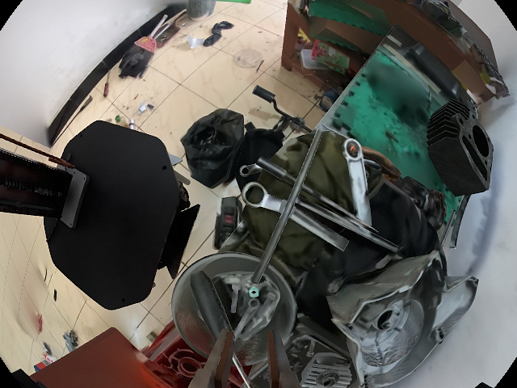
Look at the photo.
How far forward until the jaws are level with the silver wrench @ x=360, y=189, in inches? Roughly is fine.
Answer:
5 in.
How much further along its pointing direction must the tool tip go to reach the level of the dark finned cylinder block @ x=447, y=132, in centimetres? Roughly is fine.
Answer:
8 cm.
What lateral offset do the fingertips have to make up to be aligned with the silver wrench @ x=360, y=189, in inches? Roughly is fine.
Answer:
Right 5 in.
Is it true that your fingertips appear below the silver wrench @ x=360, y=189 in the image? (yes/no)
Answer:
Yes.
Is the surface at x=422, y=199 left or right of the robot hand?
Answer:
Right.
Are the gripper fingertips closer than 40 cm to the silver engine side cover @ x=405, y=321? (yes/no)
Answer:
Yes.
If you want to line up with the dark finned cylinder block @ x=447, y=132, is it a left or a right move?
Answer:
Right.
